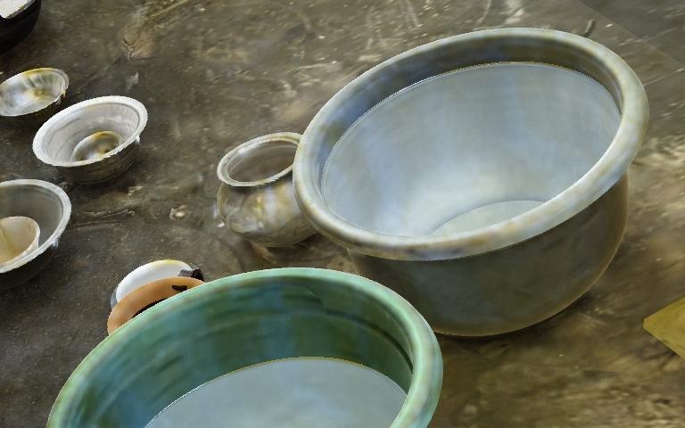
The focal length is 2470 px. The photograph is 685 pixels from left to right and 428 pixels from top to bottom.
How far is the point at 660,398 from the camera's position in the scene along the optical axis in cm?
295.6

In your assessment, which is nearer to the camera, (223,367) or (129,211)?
(223,367)

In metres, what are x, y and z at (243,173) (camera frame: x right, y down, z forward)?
(-0.138, -0.057, 3.451)

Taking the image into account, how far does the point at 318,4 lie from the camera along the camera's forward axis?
388.5 cm

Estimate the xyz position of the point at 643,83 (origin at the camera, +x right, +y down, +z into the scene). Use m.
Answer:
(0.425, -0.185, 3.490)

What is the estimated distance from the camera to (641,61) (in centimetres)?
353.3

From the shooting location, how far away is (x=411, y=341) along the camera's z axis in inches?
110.07

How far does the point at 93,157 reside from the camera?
144.98 inches

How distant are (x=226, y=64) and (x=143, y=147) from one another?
0.718 feet

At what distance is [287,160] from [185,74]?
0.420 meters

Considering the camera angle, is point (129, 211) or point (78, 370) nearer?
point (78, 370)

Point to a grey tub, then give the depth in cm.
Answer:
[495, 242], 292.0 cm

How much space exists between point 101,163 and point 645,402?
0.994 metres

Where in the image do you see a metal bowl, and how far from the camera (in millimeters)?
(36, 90), 3867 millimeters

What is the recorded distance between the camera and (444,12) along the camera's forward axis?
377.3cm

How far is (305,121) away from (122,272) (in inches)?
15.04

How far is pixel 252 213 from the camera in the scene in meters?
3.317

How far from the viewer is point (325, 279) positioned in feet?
9.606

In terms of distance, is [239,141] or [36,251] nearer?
[36,251]
